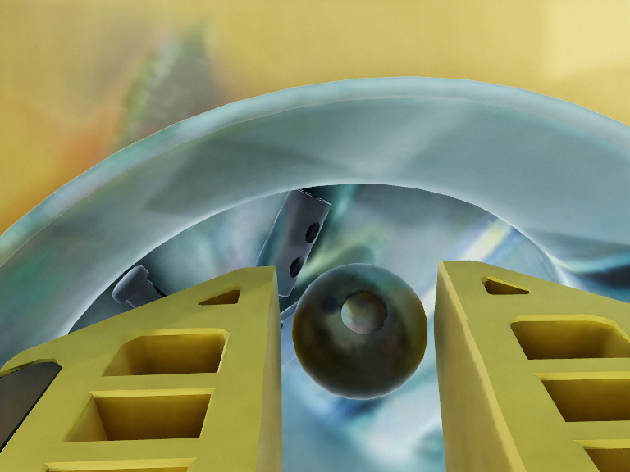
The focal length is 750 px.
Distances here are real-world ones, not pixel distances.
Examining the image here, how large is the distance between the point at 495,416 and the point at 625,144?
4.1 centimetres

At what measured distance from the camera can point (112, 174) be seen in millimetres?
76

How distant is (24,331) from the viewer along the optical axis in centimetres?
9.1

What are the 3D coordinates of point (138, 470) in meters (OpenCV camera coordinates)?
(-0.013, 0.018, 0.056)

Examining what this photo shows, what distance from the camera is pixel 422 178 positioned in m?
0.10

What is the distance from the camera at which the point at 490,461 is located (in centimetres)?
6.5

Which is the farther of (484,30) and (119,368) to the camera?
(484,30)

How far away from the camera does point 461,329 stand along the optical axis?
0.08m

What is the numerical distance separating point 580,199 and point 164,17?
7.5 centimetres

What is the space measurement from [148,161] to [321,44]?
6.4cm

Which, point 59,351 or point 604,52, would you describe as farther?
point 604,52

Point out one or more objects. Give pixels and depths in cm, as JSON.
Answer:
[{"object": "round dark bead", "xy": [375, 346], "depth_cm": 9.1}, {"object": "dark flanged cylinder", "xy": [125, 289], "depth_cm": 12.5}]

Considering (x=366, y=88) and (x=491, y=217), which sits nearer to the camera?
(x=366, y=88)

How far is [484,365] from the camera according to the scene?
0.07 metres

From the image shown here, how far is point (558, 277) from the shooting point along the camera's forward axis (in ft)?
0.49

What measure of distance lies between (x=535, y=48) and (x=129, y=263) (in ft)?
0.29

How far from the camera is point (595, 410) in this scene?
0.07 m

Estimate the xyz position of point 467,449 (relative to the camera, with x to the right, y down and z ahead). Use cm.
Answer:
(1.6, 2.3, 7.9)
